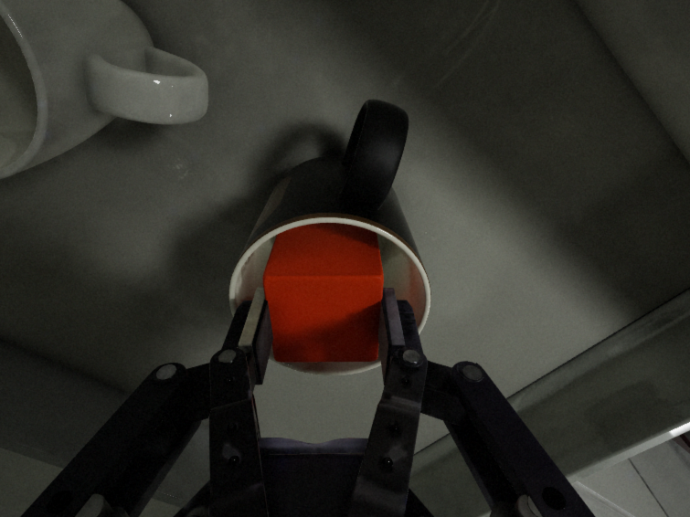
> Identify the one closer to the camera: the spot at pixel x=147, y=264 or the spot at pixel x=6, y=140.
The nearer one is the spot at pixel x=6, y=140.
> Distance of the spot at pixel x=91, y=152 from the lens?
That's 21.6cm.
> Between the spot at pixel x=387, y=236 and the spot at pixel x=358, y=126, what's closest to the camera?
The spot at pixel x=387, y=236 is closest.
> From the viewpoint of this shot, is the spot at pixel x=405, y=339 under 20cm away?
Yep.
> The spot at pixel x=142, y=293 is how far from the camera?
The spot at pixel x=142, y=293 sits about 27.2cm away.
